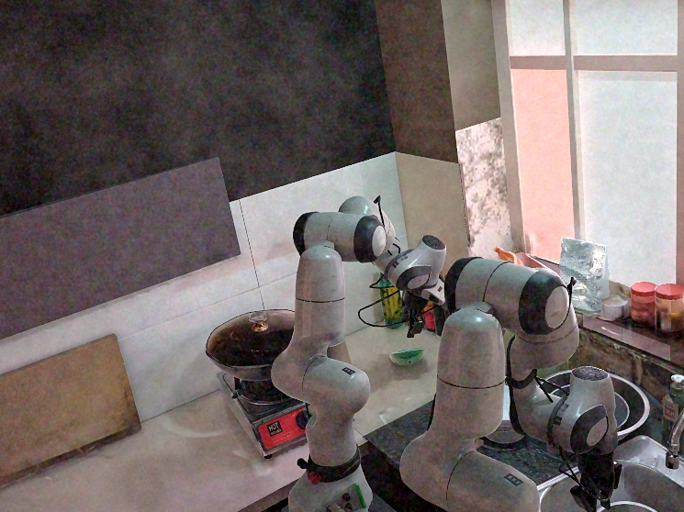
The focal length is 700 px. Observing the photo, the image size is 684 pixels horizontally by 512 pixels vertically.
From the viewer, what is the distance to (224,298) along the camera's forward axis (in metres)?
2.27

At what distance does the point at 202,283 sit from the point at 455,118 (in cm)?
93.7

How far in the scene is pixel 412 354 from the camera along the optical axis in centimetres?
224.1

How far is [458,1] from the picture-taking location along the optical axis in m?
2.04

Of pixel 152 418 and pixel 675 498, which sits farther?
pixel 152 418

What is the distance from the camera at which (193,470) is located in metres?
1.96

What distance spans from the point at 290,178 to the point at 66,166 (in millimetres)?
684

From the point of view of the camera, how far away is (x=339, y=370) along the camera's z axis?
150.7 centimetres

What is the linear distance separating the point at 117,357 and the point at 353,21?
1281 millimetres

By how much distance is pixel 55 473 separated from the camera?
2050 mm

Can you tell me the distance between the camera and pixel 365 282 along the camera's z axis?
8.302 feet

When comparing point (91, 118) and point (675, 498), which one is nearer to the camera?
point (675, 498)

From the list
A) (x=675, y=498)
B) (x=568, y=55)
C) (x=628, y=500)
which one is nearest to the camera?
(x=675, y=498)

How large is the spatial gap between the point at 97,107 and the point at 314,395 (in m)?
1.03

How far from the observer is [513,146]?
221.8cm

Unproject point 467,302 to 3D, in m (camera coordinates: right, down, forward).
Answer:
(0.208, 0.076, 1.162)

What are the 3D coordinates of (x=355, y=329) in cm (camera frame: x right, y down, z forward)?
(5.0, 26.9, 255.9)
